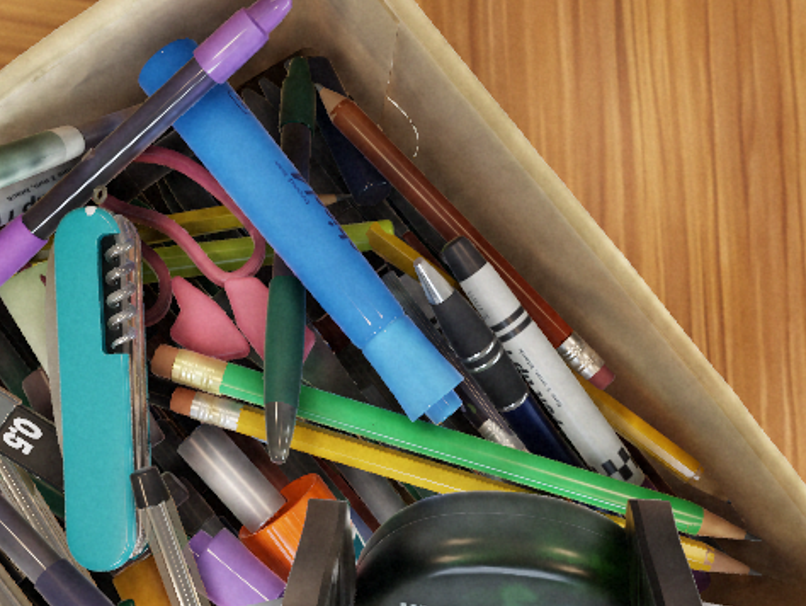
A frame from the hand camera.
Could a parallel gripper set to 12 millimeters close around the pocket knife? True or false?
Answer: False
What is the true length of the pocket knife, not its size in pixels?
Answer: around 91 millimeters
